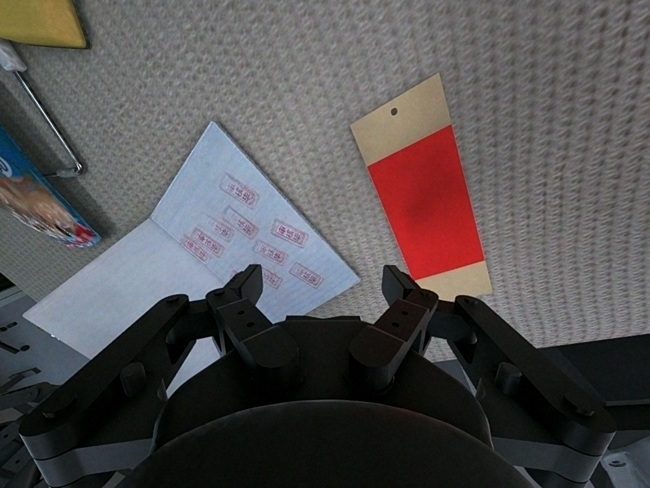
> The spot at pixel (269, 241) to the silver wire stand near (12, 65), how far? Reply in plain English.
Roughly 27.1 cm.
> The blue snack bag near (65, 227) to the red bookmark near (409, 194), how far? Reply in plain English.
Roughly 38.1 cm.
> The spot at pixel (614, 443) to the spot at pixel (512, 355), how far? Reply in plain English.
Roughly 41.0 cm.
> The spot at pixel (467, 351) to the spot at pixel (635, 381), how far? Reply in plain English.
Roughly 39.6 cm.
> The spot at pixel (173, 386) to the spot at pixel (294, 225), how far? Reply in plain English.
Roughly 24.3 cm.
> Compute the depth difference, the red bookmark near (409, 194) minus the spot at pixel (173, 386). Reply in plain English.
I'd say -6.2 cm.
